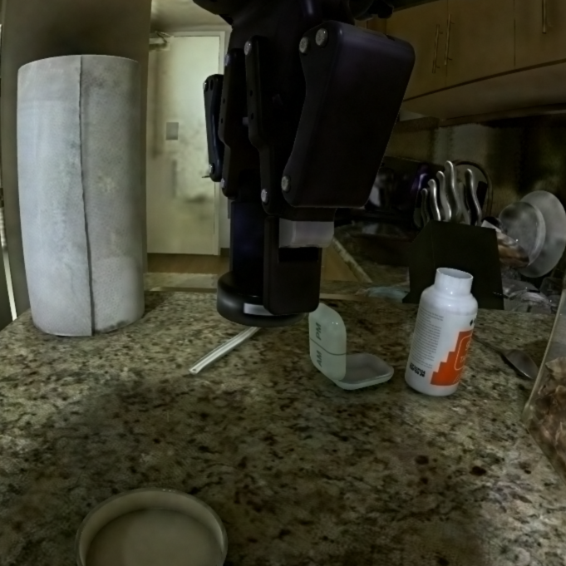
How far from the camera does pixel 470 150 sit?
5.501 ft

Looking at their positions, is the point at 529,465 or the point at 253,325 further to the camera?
the point at 529,465

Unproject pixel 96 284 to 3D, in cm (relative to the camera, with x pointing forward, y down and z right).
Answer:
(40.2, -0.1, -18.5)

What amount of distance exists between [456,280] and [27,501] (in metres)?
0.338

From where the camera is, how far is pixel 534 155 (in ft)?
3.994

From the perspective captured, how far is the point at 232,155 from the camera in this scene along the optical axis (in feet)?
0.600

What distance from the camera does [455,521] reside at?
211 millimetres

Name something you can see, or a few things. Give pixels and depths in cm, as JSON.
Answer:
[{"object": "white paper towel roll", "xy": [96, 165], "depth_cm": 37.0}, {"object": "white pill bottle", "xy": [451, 316], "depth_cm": 32.3}]

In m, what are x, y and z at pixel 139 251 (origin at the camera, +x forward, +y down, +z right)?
(0.448, -0.036, -0.155)

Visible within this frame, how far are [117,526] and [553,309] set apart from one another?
2.806 feet

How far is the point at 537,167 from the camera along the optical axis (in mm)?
1208

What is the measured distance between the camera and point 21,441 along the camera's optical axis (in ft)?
0.791

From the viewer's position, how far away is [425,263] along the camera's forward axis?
2.269 ft

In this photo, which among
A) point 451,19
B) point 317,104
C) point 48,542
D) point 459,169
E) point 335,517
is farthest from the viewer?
point 459,169

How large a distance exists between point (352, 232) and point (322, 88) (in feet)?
5.453

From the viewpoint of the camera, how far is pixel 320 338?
1.094ft

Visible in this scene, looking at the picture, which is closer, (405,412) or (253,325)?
(253,325)

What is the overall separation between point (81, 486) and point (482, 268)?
0.650 meters
